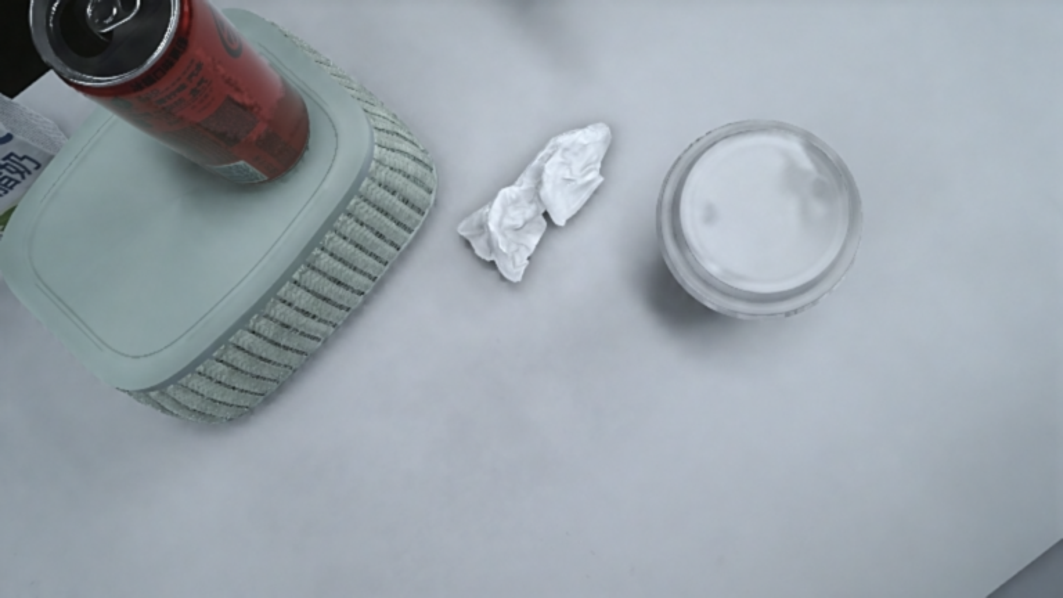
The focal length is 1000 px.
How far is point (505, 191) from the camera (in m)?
0.561
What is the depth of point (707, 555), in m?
0.548
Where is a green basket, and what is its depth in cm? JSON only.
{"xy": [159, 290], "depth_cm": 48.7}
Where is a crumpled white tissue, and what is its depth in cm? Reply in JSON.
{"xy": [522, 208], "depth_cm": 56.4}
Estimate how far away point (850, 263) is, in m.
0.444
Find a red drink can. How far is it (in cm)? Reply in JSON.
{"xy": [252, 112], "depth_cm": 41.6}
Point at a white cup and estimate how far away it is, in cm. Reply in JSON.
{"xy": [784, 244], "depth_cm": 43.6}
